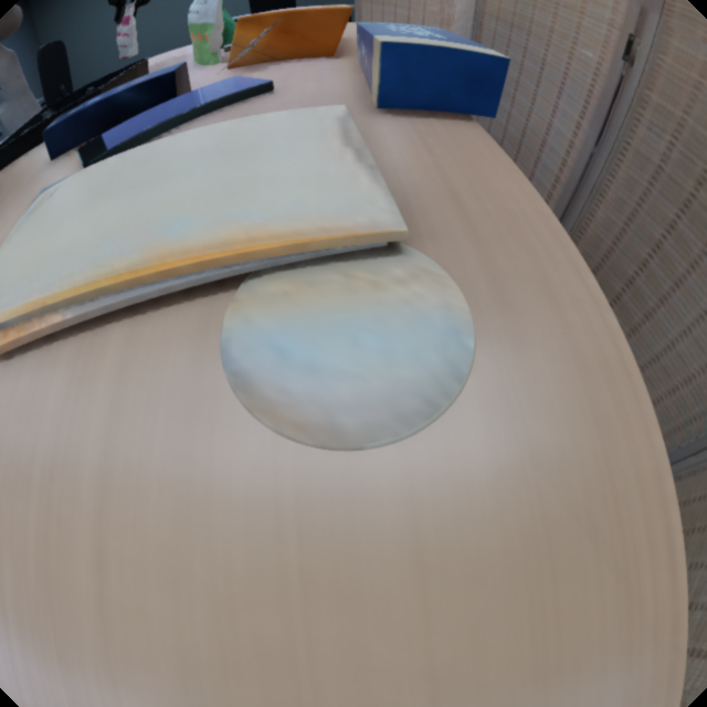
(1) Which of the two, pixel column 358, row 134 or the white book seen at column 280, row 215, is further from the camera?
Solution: pixel column 358, row 134
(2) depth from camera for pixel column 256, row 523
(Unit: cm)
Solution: 6.5
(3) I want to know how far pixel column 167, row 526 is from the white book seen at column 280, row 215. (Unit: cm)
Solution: 9.4
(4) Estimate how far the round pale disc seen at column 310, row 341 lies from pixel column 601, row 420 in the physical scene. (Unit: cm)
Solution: 8.4
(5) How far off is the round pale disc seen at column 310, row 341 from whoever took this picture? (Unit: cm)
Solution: 8.5
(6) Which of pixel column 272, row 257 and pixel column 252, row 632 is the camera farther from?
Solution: pixel column 272, row 257
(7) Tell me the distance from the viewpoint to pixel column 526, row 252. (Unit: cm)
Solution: 10.7
